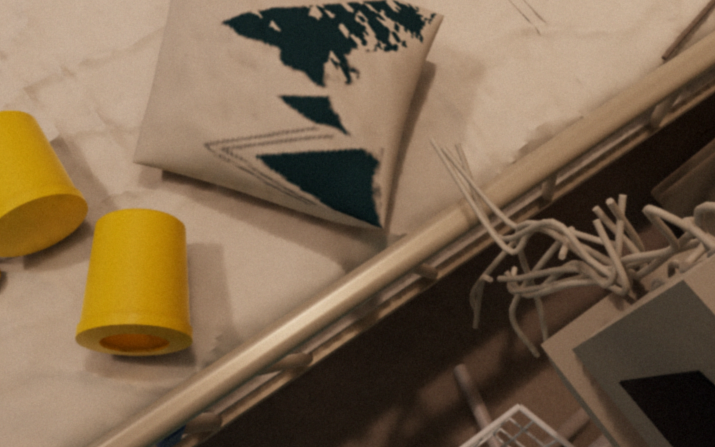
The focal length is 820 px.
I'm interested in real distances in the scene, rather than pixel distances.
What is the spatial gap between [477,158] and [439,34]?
0.646 feet

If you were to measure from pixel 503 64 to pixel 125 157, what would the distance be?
0.54 metres

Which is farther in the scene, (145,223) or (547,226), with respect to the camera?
(145,223)

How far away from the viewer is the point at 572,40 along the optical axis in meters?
1.20

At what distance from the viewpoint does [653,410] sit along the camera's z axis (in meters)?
0.66

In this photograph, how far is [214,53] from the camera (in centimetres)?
96.9

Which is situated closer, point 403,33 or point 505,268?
point 403,33

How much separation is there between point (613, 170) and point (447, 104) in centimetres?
84.0

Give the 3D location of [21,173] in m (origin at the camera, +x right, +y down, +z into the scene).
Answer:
(-0.388, -0.058, 0.922)

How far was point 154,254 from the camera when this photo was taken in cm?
91.6

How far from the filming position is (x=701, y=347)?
0.56 meters

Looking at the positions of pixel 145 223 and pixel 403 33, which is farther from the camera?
pixel 403 33

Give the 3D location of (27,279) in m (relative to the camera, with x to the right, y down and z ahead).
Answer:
(-0.413, 0.070, 1.004)

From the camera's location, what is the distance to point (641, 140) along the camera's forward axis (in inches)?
53.22

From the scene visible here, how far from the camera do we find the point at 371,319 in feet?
3.95

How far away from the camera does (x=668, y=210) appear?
175.2 cm

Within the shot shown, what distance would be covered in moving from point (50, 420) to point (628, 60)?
0.91 m
